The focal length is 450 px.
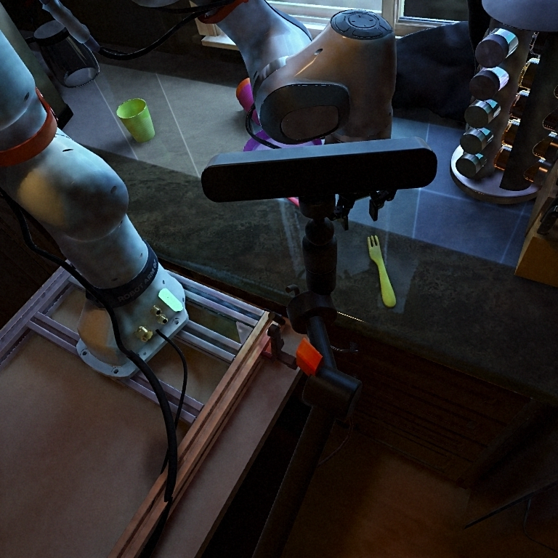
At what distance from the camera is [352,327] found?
78.0 centimetres

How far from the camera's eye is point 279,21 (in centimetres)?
56.5

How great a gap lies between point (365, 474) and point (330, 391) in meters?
1.273

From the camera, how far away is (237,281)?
86.7 cm

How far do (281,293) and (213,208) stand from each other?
0.279 meters

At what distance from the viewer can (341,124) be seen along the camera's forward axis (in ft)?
1.801

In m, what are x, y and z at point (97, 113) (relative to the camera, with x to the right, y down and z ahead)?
(-0.511, -0.466, 1.258)

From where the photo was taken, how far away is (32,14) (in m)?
1.543

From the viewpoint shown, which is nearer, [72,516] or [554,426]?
[72,516]

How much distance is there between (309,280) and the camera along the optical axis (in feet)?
1.397

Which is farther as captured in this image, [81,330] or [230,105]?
[230,105]

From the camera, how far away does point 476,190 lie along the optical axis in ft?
2.803

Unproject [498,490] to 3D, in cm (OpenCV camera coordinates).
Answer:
(49.5, 47.7, 100.5)

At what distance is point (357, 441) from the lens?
1535 millimetres

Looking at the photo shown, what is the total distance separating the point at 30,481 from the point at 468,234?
0.888 meters

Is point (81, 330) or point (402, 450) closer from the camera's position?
point (81, 330)

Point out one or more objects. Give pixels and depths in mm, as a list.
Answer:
- lime green plastic utensil [383, 277]: 805 mm
- short cylinder [466, 163]: 826 mm

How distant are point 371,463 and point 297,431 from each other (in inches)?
18.68
